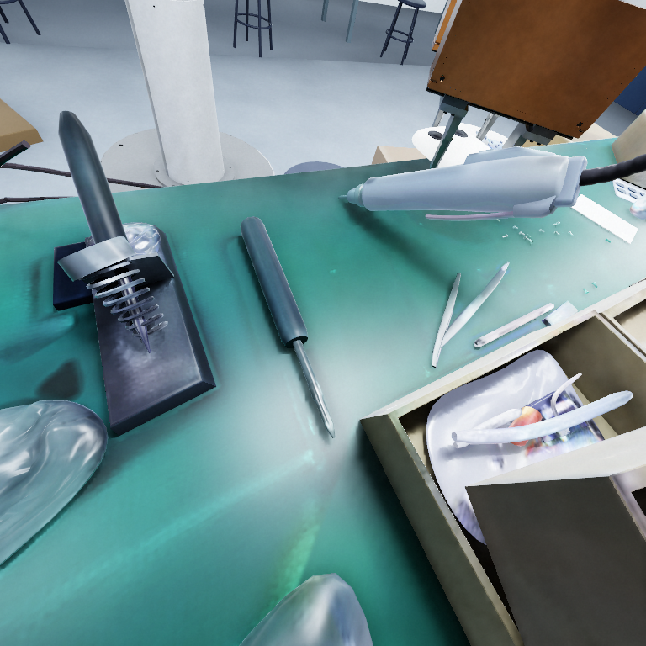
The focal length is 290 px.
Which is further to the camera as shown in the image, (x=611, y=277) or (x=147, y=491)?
(x=611, y=277)

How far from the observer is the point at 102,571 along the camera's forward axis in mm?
150

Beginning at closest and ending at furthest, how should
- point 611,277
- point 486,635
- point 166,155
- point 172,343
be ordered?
point 486,635
point 172,343
point 611,277
point 166,155

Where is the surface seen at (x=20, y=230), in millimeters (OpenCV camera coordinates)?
(-251, -76, 244)

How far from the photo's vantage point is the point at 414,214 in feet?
1.193

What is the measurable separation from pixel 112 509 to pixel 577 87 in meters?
0.464

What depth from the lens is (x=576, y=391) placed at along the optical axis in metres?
0.264

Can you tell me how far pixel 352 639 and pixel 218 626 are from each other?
0.221 feet

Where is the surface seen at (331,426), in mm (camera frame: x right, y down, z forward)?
(6, 69, 197)

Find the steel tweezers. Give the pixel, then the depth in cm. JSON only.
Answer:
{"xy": [435, 357], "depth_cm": 25.5}

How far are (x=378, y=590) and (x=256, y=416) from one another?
122 mm

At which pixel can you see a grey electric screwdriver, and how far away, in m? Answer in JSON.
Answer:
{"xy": [499, 182], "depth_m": 0.211}

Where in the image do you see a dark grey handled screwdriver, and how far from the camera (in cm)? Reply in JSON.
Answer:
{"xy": [284, 316], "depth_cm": 22.5}

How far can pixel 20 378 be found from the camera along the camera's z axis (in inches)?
7.40

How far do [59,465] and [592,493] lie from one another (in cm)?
23.2

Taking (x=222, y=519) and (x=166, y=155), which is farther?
(x=166, y=155)

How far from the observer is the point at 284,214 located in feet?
1.044

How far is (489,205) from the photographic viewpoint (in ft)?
0.734

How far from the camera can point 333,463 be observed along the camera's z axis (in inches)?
7.76

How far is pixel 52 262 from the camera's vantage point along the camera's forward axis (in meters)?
0.235
